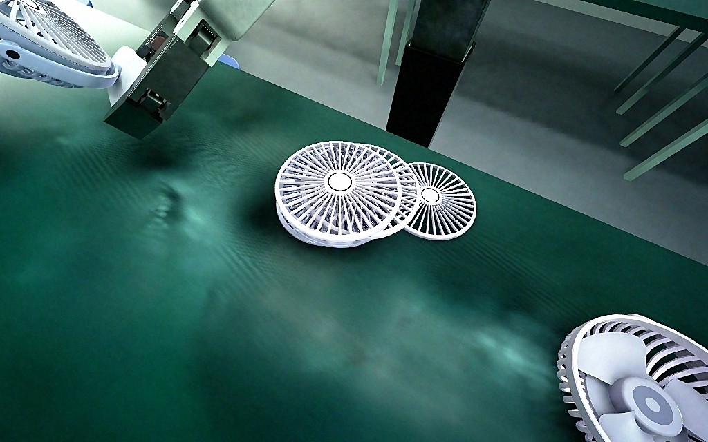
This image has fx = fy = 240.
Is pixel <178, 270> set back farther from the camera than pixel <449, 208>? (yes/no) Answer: no
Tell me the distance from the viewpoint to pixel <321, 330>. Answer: It's 25.4 cm away.
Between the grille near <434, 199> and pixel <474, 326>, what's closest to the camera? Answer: Should be pixel <474, 326>.
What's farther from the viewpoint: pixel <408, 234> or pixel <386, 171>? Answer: Pixel <408, 234> lies farther out.
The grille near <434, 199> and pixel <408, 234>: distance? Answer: The distance is about 7.0 cm.
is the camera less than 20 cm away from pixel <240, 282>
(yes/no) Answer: no
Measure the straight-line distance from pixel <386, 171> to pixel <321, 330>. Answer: Best guess: 18.8 cm.
